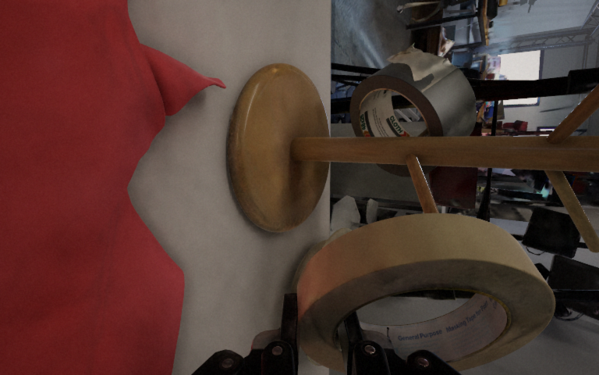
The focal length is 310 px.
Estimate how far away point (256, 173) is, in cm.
26.5
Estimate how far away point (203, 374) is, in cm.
10.9
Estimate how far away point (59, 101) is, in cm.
12.9
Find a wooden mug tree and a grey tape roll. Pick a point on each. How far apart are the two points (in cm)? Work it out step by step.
Wooden mug tree: pixel (281, 125), depth ≈ 29.0 cm
Grey tape roll: pixel (452, 92), depth ≈ 25.0 cm
Offset in the image plane ≈ 14.1 cm
Depth offset = 29.0 − 25.0 = 4.0 cm
Straight-line distance = √(offset in the image plane² + depth offset²) = √(14.1² + 4.0²) = 14.7 cm
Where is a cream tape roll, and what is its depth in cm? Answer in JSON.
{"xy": [390, 256], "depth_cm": 11.7}
